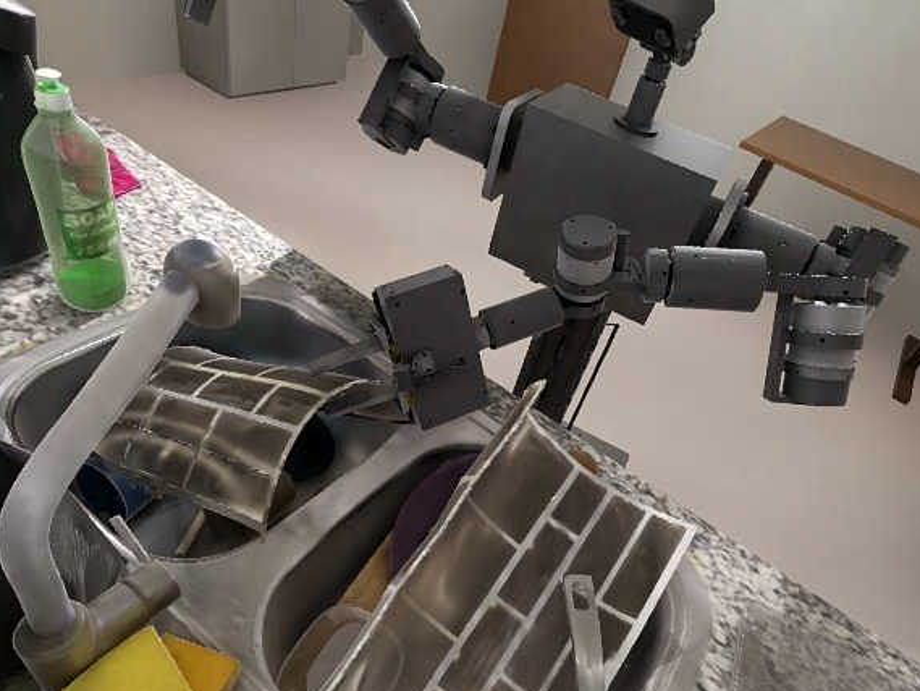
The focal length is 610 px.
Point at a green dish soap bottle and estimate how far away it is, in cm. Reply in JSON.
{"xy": [71, 232], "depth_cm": 72.3}
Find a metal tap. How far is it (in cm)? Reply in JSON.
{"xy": [126, 604], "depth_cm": 48.0}
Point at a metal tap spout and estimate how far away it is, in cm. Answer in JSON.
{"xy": [33, 568], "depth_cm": 37.4}
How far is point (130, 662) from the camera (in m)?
0.465
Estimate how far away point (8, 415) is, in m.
0.668
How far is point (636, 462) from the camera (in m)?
2.160
